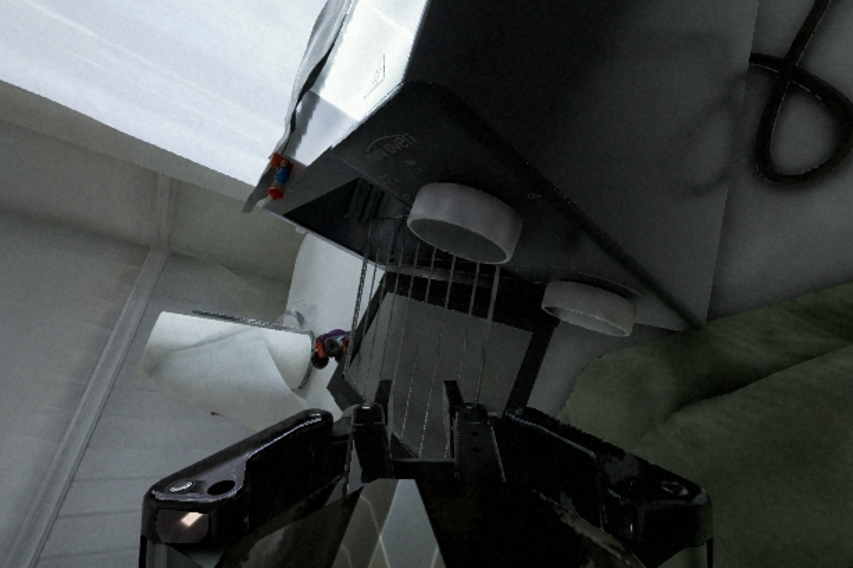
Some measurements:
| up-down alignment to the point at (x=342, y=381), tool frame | 2.4 inches down |
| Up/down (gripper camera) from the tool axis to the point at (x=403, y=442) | down |
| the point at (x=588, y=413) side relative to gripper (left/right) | right |
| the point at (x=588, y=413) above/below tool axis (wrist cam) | 0.7 inches down |
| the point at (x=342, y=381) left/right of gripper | left |
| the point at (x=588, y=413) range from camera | 7.7 inches |
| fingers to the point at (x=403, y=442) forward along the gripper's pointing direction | 4.2 inches |
